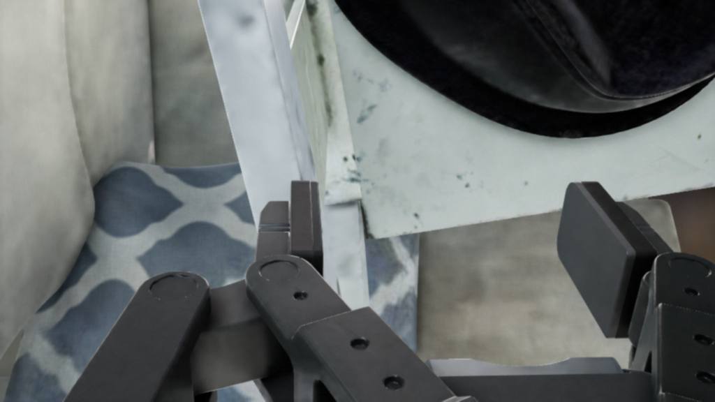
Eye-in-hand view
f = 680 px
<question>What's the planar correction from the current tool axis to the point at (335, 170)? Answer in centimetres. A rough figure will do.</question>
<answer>The gripper should go 2 cm left and 11 cm down.</answer>
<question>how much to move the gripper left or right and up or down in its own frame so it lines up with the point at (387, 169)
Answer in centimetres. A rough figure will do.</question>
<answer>You'd move 2 cm right and 11 cm down.</answer>
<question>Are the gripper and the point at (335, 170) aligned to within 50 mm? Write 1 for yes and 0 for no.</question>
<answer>0</answer>
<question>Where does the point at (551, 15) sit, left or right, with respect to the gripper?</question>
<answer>The point at (551, 15)? right.</answer>
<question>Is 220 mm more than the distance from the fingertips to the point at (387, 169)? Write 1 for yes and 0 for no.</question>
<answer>0</answer>
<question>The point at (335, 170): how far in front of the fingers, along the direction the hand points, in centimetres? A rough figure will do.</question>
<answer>27 cm forward.</answer>
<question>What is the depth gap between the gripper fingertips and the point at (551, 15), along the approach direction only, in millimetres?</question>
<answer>154 mm.</answer>
